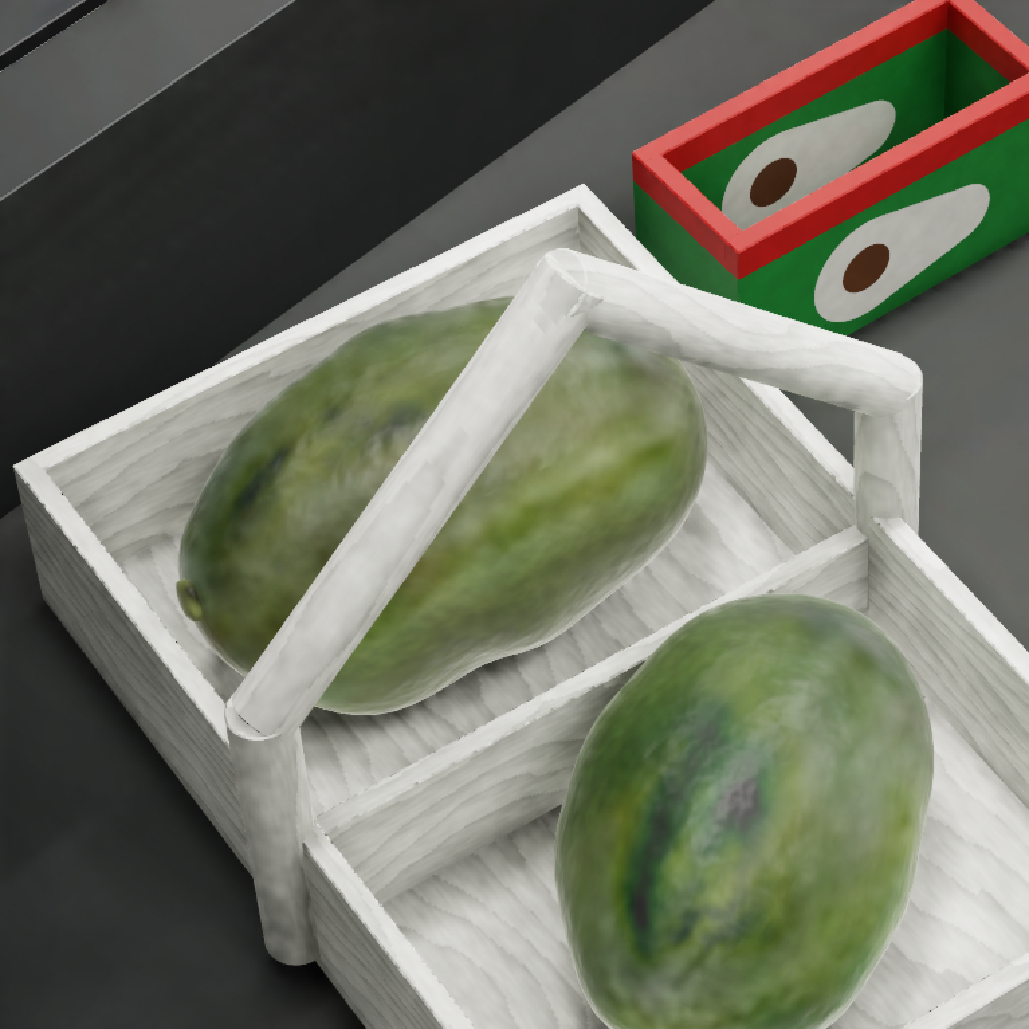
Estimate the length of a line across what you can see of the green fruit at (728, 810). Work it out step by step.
Real size ≈ 5.8 cm
Edge pixels: (560, 810), (928, 810)
Size in the image = 928 - 560 = 368 px
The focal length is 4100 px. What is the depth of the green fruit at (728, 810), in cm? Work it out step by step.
Distance = focal length * real size / size in the image = 4100 * 5.8 / 368 = 64.6 cm
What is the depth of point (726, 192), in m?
0.757
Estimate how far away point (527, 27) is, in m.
0.776
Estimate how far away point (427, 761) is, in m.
0.660
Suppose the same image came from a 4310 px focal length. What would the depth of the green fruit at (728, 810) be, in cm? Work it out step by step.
Distance = focal length * real size / size in the image = 4310 * 5.8 / 368 = 67.9 cm
